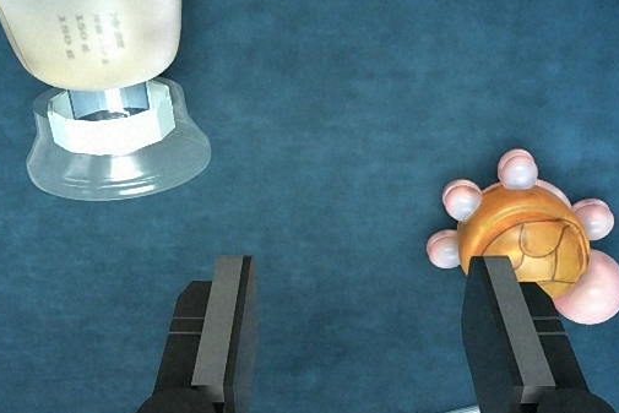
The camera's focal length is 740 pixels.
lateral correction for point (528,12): Right
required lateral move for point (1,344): Left
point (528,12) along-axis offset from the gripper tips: 13.7 centimetres
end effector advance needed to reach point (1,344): 12.0 centimetres
